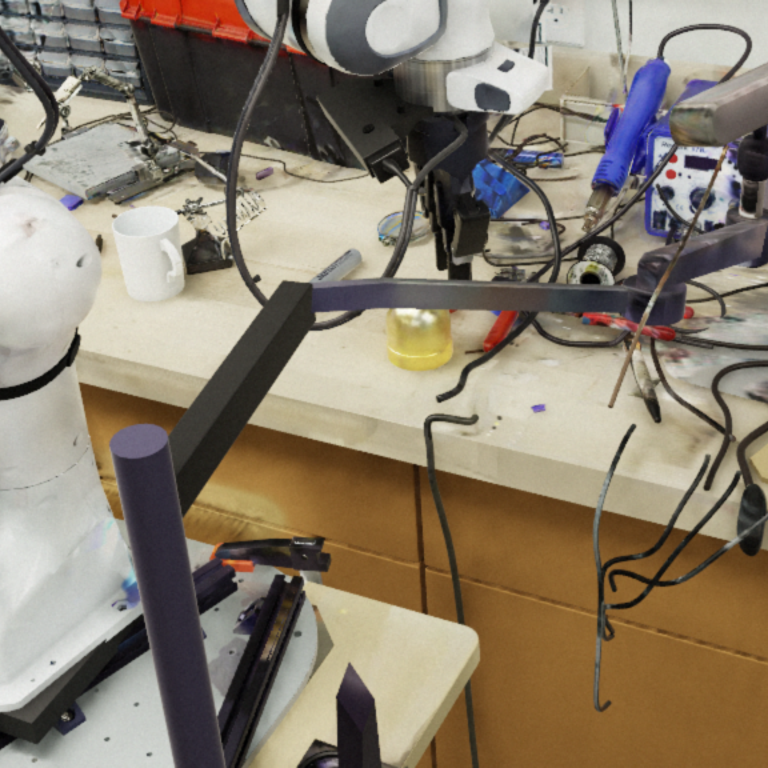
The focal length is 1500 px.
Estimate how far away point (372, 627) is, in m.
1.275
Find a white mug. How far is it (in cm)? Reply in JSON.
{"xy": [142, 235], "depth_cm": 167.6}
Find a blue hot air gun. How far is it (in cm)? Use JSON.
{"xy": [650, 80], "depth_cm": 168.5}
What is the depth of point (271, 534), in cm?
164.4
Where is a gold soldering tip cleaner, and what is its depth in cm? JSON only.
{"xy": [399, 362], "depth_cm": 150.2}
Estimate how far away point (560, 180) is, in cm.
183.2
